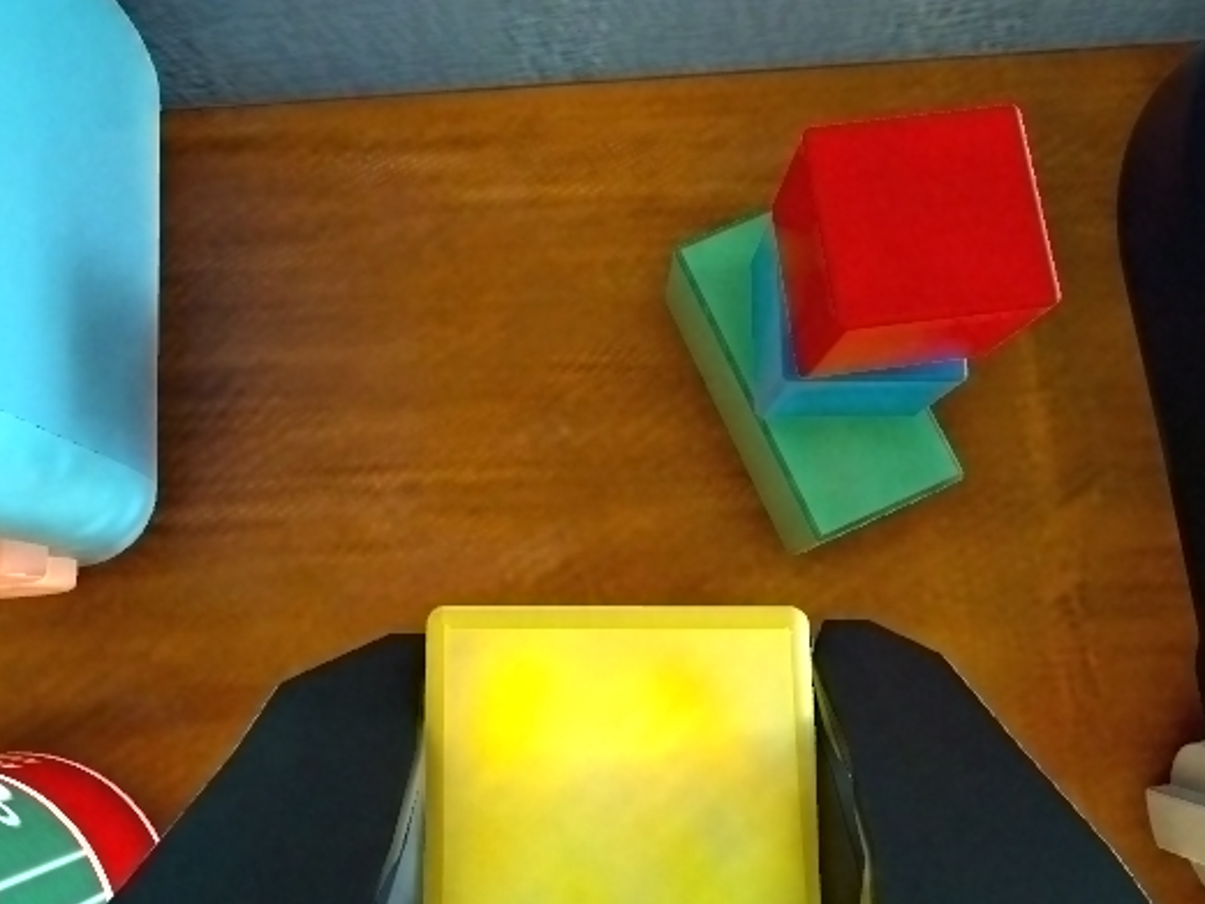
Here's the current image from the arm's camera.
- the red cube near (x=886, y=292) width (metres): 0.04
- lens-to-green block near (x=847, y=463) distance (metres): 0.20
